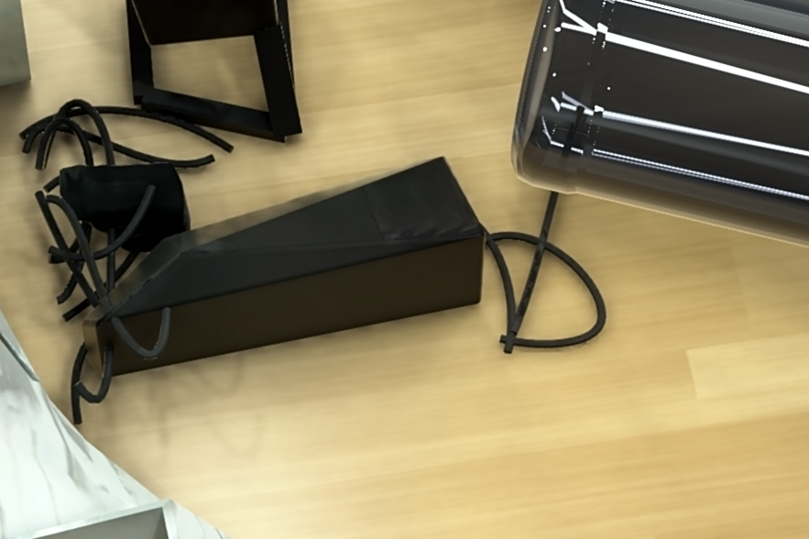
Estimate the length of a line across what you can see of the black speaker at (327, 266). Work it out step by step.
Real size ≈ 16.2 cm
Opposite edges: (83, 341), (479, 221)
Apparent size = sqrt((479 - 83)^2 + (341 - 221)^2) = 414 px
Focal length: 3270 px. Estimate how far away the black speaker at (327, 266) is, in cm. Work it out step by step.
Distance from the camera = focal length * real size / apparent size = 3270 * 16.2 / 414 = 128.0 cm
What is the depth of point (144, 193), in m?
1.314
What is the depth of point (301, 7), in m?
1.401
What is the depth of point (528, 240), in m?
1.339
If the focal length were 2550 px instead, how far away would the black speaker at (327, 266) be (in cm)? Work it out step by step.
Distance from the camera = focal length * real size / apparent size = 2550 * 16.2 / 414 = 99.8 cm
